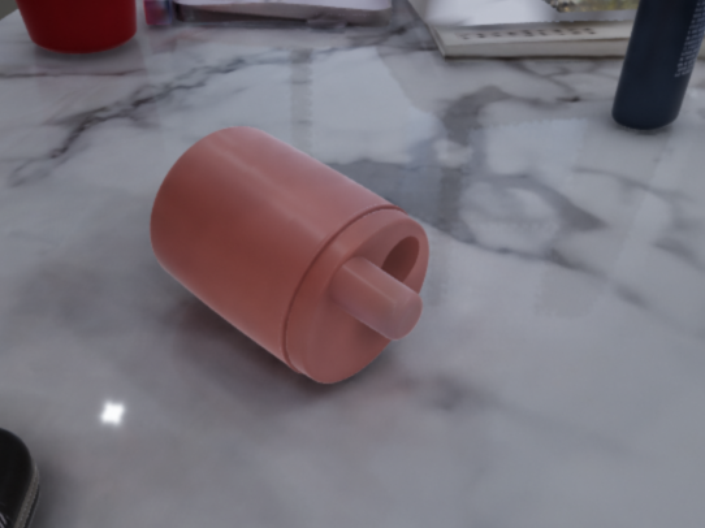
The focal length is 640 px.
Judge whether the salmon pink cylinder near (223, 234) lies more than 28 centimeters away from the camera. Nope.
Is the distance from the camera to the point at (151, 27) greater than the distance to the point at (176, 470)? Yep.
The point at (465, 95) — depth? 35.9 centimeters.
Tell me the distance from the camera to the point at (316, 498). 15.8 centimeters.
Is the point at (115, 81) in excess of 79 centimeters from the lens? Nope.
Tell me if the point at (277, 217) is farther away than the point at (665, 105). Nope.
How far would I have to move to get from the salmon pink cylinder near (223, 234) to the point at (115, 81) in a straight line? 23.1 centimeters.
